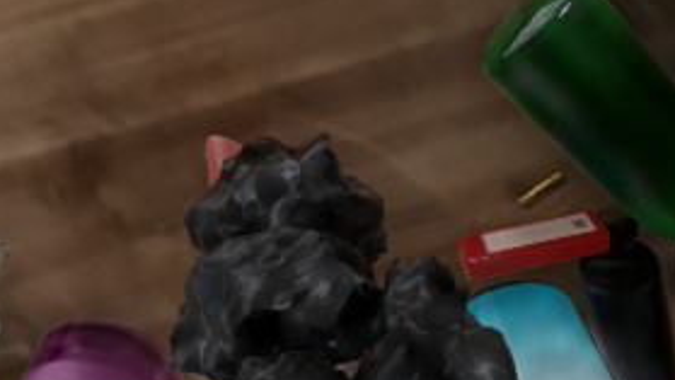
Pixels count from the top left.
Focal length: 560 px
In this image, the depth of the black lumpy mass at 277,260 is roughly 12.8 centimetres.
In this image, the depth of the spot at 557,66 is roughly 17.0 centimetres.
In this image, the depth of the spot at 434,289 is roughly 12.3 centimetres.
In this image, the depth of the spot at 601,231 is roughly 22.1 centimetres.
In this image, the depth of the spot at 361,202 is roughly 15.6 centimetres.
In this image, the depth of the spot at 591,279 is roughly 22.6 centimetres.
